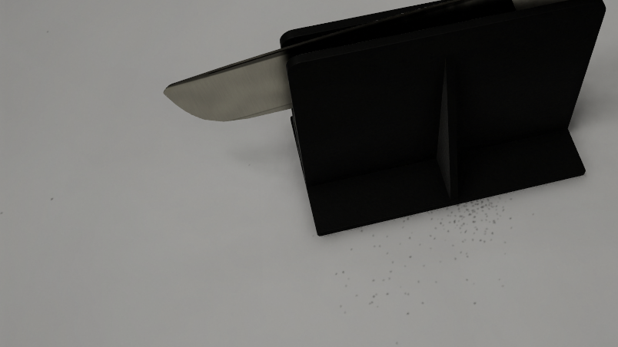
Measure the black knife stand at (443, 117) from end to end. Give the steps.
Actual span ≈ 15.9 cm
Edge pixels: (296, 148), (580, 90)
Apparent span = √((580 - 296)² + (148 - 90)²) = 290 px
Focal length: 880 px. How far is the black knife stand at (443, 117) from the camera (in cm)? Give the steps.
Depth = focal length · actual span / apparent span = 880 · 15.9 / 290 = 48.2 cm
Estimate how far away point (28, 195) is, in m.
0.502
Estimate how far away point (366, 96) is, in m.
0.438
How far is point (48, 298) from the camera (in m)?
0.469
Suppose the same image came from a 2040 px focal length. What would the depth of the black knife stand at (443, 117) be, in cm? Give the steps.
Depth = focal length · actual span / apparent span = 2040 · 15.9 / 290 = 111.8 cm
